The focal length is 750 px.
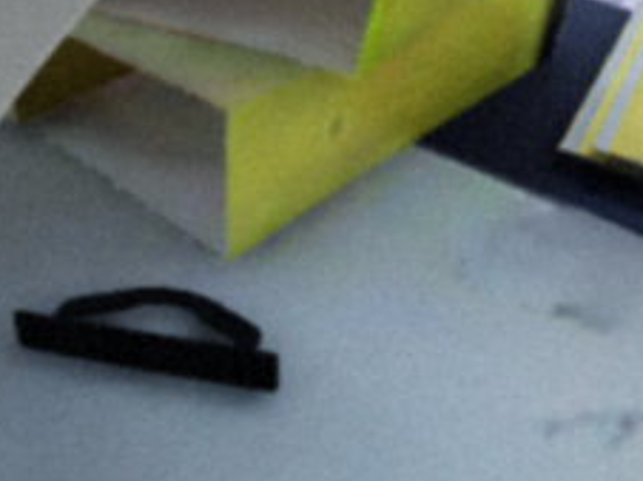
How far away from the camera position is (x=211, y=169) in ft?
0.72

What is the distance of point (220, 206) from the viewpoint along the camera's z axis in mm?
206

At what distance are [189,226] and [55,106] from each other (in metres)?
0.09

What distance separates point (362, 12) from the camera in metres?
0.20

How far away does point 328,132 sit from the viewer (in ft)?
0.64

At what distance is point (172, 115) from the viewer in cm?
24.7

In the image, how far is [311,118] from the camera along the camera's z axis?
186 mm

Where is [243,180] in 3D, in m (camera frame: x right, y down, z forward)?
(-0.019, -0.014, 0.176)

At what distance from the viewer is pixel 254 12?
20.3cm

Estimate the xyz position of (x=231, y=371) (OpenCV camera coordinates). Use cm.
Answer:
(-1.9, 2.7, 15.5)

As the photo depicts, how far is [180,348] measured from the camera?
15.5 centimetres

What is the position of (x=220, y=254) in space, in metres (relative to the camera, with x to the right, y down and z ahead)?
(-0.026, 0.003, 0.190)

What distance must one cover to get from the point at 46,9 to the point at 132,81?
0.24m

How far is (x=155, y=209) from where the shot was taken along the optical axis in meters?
0.20
